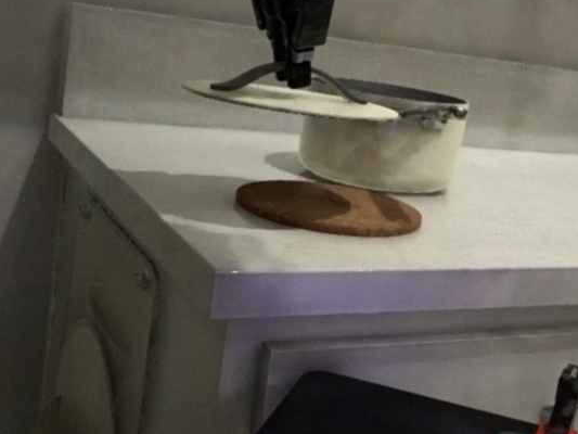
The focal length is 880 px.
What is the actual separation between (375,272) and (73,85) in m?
0.655

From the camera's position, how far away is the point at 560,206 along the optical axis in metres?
1.055

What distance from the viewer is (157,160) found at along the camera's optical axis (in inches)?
39.46

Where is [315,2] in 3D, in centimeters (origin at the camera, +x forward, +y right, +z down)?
(71.7, 2.1, -17.7)

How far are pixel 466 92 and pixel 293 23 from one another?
0.745 meters

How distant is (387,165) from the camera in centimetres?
96.7

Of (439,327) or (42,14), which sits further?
(42,14)

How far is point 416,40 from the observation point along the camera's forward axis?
1.434 meters

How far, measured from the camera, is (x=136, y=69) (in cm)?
122.3

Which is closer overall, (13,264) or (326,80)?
(326,80)

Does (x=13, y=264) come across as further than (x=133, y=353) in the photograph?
Yes

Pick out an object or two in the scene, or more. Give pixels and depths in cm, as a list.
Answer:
- brown coaster (337, 218): 79.8 cm
- cream lid (269, 96): 78.3 cm

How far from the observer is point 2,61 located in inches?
46.78

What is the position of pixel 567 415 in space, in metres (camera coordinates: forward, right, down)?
(0.609, 0.195, 0.139)

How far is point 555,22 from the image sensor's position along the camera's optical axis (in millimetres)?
1540

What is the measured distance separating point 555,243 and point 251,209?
305 mm

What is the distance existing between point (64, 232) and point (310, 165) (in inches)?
16.31

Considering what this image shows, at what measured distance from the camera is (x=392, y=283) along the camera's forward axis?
70.1 cm
